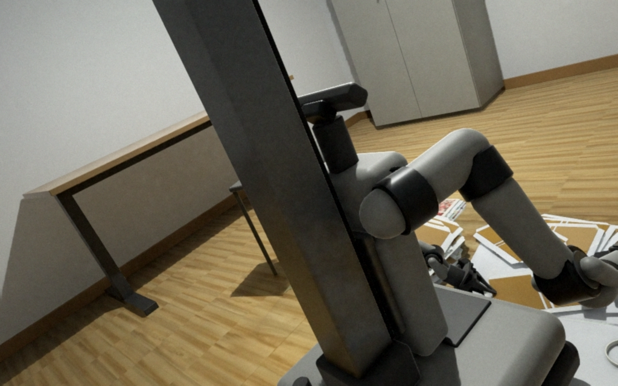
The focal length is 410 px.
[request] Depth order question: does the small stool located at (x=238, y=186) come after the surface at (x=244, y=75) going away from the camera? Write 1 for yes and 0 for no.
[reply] 1
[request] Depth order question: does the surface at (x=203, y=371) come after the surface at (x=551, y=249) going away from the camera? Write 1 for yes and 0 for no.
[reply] 1
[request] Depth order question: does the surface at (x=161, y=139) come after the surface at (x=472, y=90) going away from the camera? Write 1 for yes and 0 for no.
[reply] 0
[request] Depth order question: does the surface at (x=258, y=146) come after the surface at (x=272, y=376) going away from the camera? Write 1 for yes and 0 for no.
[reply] 0
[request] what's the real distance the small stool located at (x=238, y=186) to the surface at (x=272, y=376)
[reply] The distance is about 0.74 meters.
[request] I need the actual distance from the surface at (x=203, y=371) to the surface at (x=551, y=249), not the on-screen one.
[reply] Straight line: 1.20 meters.
